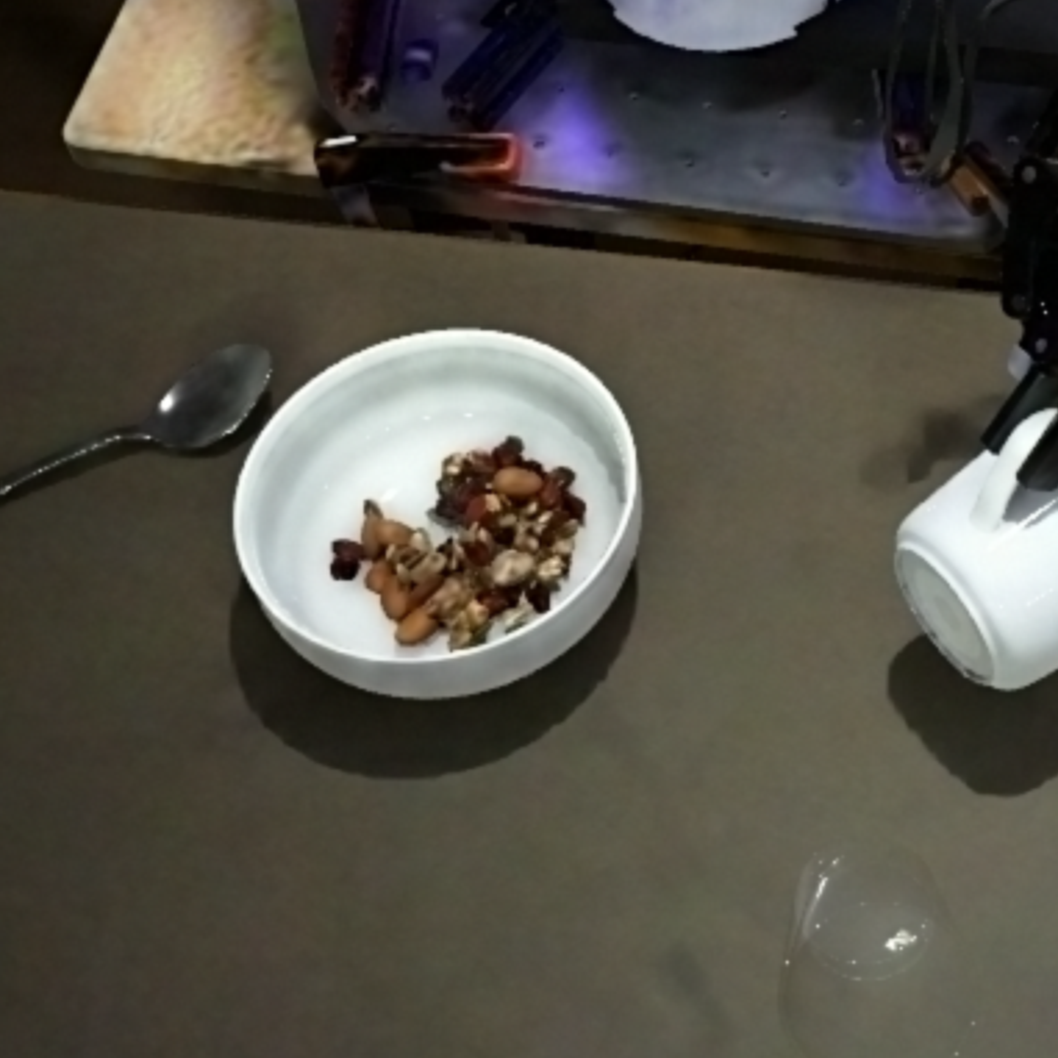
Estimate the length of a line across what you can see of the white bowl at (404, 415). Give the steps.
Actual span ≈ 16.1 cm
Edge pixels: (261, 604), (625, 422)
Span in the image = √((625 - 261)² + (604 - 422)²) = 407 px
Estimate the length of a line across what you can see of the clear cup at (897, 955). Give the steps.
Actual span ≈ 7.0 cm
Edge pixels: (783, 955), (971, 955)
Span in the image = 971 - 783 = 188 px
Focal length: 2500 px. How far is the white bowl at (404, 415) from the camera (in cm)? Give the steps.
Depth = focal length × actual span / span in the image = 2500 × 16.1 / 407 = 98.9 cm
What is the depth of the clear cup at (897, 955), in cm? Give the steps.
Depth = focal length × actual span / span in the image = 2500 × 7.0 / 188 = 93.1 cm
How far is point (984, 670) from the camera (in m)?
0.947
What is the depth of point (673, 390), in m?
1.111
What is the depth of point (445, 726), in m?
1.015
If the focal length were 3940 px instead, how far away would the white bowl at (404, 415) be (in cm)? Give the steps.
Depth = focal length × actual span / span in the image = 3940 × 16.1 / 407 = 155.9 cm
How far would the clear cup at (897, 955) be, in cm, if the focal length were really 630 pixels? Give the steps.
Depth = focal length × actual span / span in the image = 630 × 7.0 / 188 = 23.5 cm
